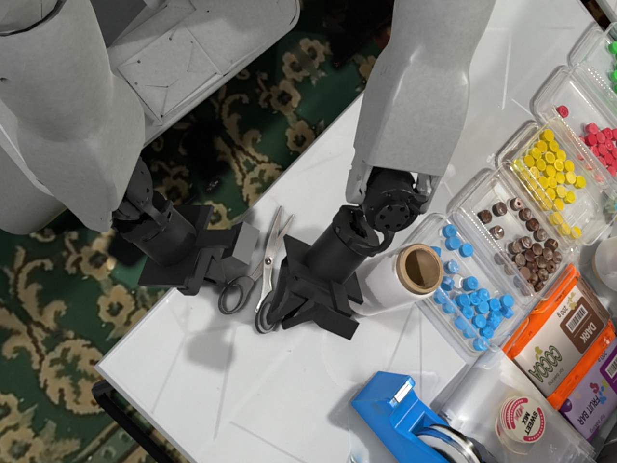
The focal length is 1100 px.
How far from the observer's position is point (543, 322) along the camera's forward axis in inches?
60.37

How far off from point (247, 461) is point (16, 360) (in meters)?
0.41

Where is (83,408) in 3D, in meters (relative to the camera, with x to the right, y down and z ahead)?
(-0.313, 0.246, 1.532)

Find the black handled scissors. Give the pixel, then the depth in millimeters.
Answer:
[247, 282], 1323 millimeters

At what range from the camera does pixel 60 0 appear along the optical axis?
37.37 inches

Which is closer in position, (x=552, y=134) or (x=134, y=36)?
(x=134, y=36)

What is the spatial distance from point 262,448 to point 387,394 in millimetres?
164

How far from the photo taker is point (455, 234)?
4.909ft

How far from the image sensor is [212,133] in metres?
1.74

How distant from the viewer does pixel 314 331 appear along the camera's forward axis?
1.36m

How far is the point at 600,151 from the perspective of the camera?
1678 millimetres

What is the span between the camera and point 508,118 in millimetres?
1616

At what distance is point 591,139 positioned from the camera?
1.68 meters

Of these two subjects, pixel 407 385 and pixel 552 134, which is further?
pixel 552 134

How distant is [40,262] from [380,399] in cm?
54.1

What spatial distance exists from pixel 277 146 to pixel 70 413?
555 mm

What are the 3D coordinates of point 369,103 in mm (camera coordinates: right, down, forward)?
(66, -138, 1193)

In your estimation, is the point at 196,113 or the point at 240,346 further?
the point at 196,113
